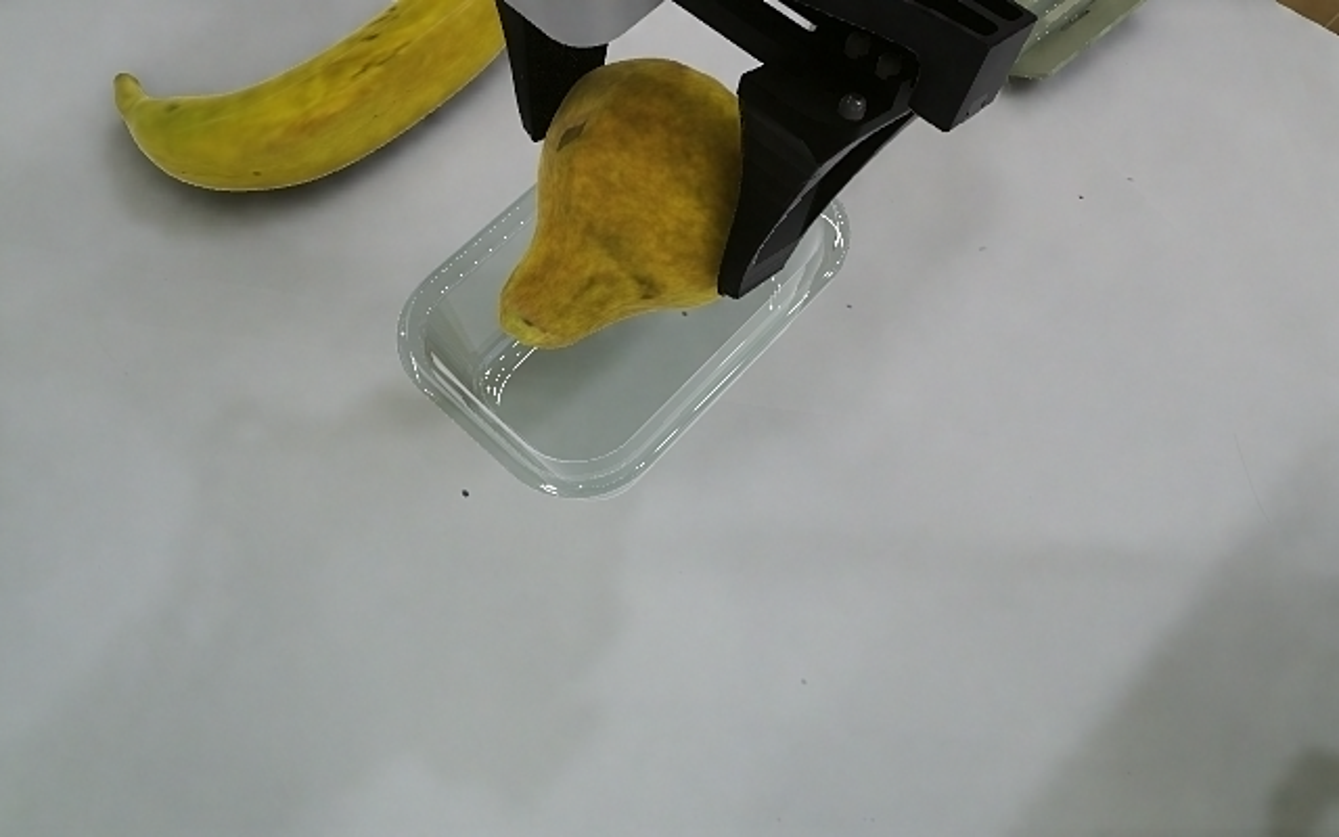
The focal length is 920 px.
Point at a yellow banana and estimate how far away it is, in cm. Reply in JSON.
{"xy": [218, 151], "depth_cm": 34.9}
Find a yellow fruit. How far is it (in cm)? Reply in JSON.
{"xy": [662, 153], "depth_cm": 23.3}
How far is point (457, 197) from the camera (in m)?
0.37
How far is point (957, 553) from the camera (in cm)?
30.7
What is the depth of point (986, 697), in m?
0.29
